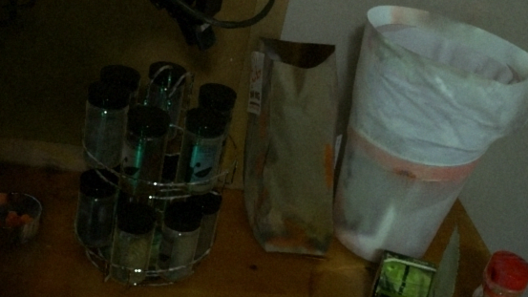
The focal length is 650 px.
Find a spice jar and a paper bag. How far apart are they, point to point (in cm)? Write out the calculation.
Spice jar: pixel (137, 220), depth ≈ 73.0 cm
Paper bag: pixel (306, 99), depth ≈ 80.1 cm
Difference across the image ≈ 23.4 cm
Depth difference = 80.1 − 73.0 = 7.1 cm
Distance = √(difference across the image² + depth difference²) = √(23.4² + 7.1²) = 24.5 cm
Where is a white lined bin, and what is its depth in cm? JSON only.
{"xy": [469, 92], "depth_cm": 76.5}
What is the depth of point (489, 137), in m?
0.834
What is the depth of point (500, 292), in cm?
79.3
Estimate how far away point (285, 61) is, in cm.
91.6
